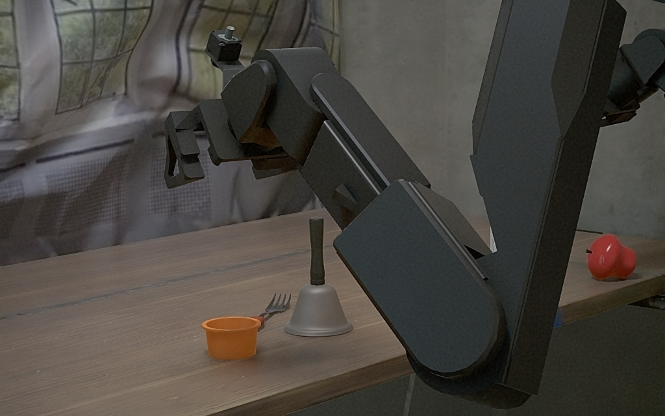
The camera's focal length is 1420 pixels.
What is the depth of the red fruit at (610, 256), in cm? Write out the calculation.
Real span ≈ 6.1 cm
Edge pixels: (587, 258), (635, 255)
Span in pixels = √((635 - 587)² + (258 - 255)²) = 48 px
Depth = focal length × real span / span in pixels = 1420 × 6.1 / 48 = 180.5 cm
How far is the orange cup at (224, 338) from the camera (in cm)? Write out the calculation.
Real span ≈ 5.2 cm
Edge pixels: (206, 338), (257, 338)
Span in pixels = 257 - 206 = 51 px
Depth = focal length × real span / span in pixels = 1420 × 5.2 / 51 = 144.8 cm
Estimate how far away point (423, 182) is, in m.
1.188
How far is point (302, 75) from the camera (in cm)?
125.8
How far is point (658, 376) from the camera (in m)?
2.118
